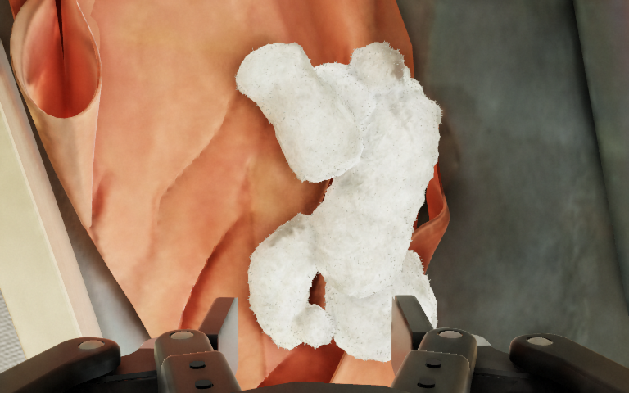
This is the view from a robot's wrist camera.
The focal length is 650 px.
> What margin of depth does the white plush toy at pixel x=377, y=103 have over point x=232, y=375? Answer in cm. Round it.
23 centimeters
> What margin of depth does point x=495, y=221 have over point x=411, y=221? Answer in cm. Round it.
14 centimeters
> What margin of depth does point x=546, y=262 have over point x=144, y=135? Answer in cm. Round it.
17 centimeters
